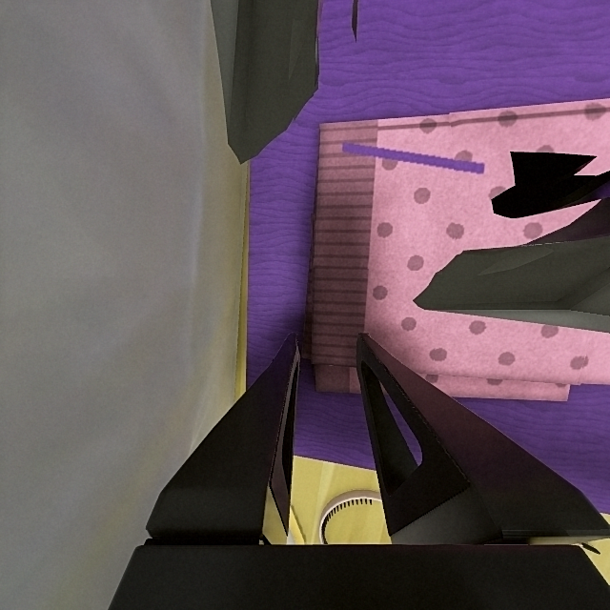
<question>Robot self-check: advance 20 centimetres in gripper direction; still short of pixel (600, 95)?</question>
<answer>no</answer>
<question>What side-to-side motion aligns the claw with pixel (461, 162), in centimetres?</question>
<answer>right by 6.9 centimetres</answer>
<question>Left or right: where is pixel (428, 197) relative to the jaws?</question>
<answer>right</answer>
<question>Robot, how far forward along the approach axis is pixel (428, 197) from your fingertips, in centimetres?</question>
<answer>around 4.5 centimetres</answer>
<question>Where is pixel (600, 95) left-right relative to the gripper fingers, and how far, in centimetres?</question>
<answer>right by 13.8 centimetres</answer>
